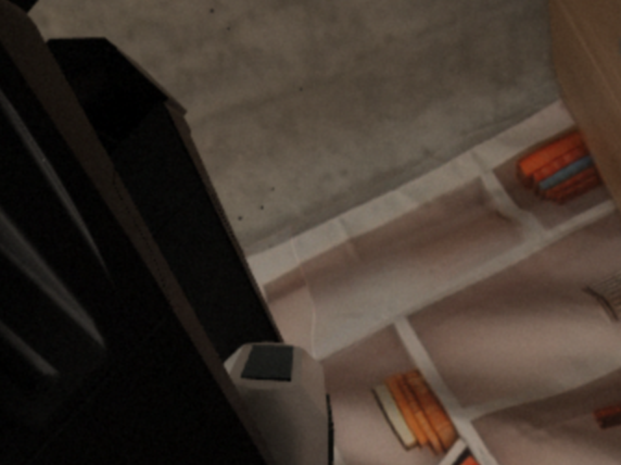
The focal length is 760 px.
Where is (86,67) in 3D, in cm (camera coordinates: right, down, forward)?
(-5.3, -3.8, 18.5)

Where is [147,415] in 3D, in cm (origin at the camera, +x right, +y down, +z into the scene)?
(-2.0, 2.3, 9.2)

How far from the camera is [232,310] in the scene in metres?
0.17

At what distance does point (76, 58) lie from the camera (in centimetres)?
18.4

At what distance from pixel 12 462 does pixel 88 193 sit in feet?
0.11

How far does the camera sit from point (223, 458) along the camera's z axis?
0.10 meters

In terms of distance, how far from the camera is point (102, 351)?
8.9 cm

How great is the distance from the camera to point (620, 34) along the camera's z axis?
0.72 m

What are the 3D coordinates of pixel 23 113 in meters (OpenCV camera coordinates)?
(-0.029, -0.012, 0.079)

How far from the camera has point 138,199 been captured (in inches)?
6.65

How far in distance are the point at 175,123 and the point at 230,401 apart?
9.0 cm

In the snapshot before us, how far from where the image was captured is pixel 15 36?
0.272ft

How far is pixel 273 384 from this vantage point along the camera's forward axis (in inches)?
4.56

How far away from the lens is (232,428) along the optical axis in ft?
0.31
